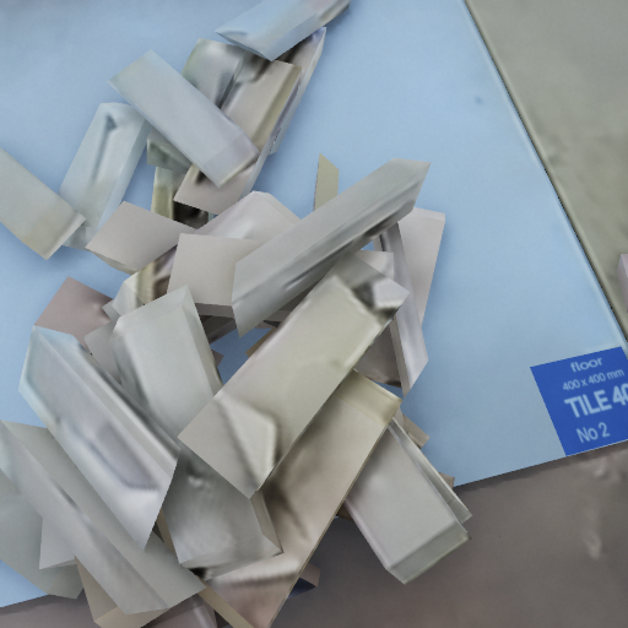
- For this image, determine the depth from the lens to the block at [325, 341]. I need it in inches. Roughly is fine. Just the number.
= 6
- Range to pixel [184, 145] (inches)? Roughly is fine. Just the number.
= 9
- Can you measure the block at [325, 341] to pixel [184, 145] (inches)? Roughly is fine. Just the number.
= 6
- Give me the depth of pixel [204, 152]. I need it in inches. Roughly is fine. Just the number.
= 9
